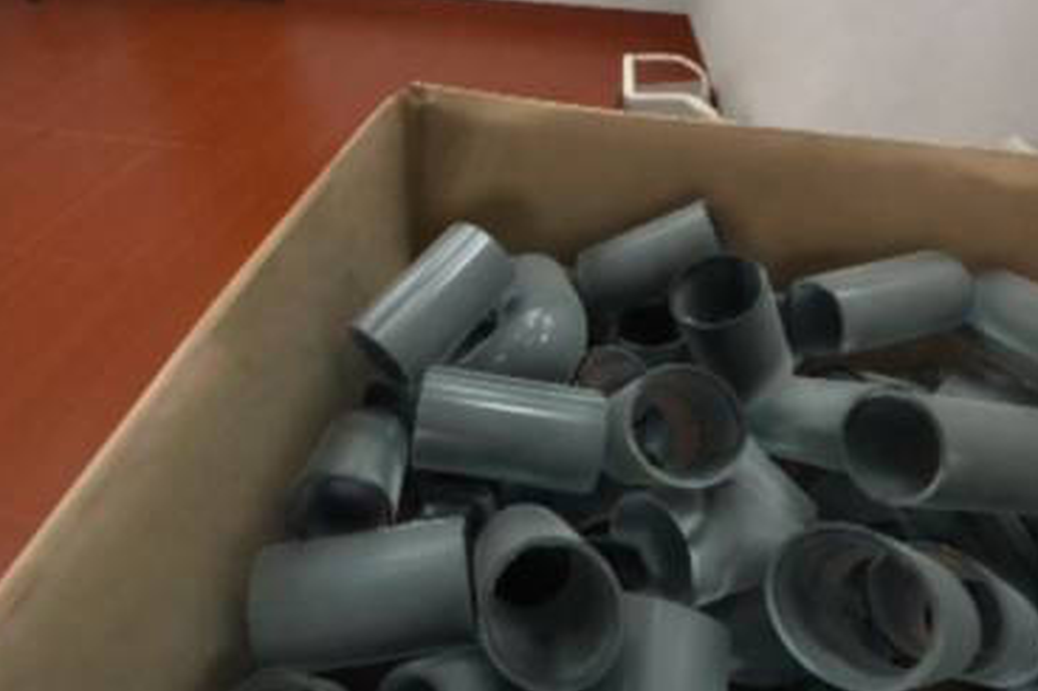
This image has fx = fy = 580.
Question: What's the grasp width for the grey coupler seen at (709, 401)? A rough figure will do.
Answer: approximately 0.03 m

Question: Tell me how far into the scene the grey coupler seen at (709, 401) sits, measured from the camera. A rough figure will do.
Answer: approximately 0.14 m

